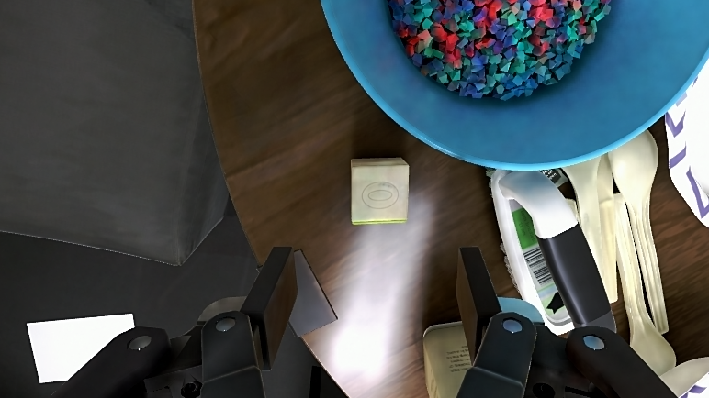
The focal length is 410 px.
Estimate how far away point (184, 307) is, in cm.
129.1
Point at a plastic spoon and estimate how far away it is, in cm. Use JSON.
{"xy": [638, 162], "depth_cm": 23.4}
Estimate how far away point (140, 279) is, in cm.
125.8
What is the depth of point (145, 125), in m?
0.839
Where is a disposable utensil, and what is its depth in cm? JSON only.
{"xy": [652, 343], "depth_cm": 26.7}
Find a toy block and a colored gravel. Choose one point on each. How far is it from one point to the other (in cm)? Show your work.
Toy block: pixel (376, 193), depth ~ 20.8 cm
Colored gravel: pixel (531, 10), depth ~ 20.8 cm
Difference in the image plane ~ 12.1 cm
Depth difference = 20.8 - 20.8 = 0.0 cm
Straight-line distance = sqrt(difference in the image plane**2 + depth difference**2) = sqrt(12.1**2 + 0.0**2) = 12.1 cm
